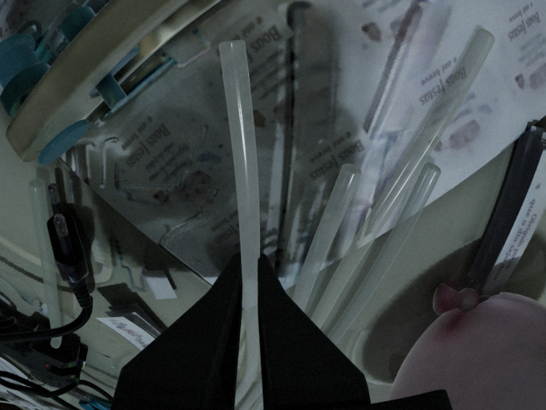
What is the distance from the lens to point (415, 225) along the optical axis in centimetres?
13.0

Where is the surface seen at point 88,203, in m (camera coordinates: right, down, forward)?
(-0.079, 0.000, 0.115)

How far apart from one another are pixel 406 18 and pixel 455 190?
78mm

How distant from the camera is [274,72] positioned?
0.09m

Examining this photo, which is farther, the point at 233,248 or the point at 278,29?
the point at 233,248

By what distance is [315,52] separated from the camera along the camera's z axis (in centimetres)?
8.5

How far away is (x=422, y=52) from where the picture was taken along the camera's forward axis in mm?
84

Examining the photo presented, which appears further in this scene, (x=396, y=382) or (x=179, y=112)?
(x=396, y=382)

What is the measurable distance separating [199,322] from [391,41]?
3.91 inches

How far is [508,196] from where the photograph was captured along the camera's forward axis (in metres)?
0.12

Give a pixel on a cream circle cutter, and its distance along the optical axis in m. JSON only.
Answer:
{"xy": [117, 50], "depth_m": 0.056}

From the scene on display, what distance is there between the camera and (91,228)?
0.12 metres

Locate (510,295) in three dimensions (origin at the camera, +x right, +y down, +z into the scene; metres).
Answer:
(0.139, 0.054, 0.136)

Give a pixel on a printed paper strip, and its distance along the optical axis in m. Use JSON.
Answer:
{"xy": [543, 180], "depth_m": 0.099}

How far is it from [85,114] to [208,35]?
47 millimetres

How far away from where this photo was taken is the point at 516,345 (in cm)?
10.4

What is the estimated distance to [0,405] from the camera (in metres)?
0.45

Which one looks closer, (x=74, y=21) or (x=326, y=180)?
(x=74, y=21)

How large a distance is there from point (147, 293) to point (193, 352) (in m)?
0.10

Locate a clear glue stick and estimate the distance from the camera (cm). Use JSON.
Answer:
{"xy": [231, 53], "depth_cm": 7.5}
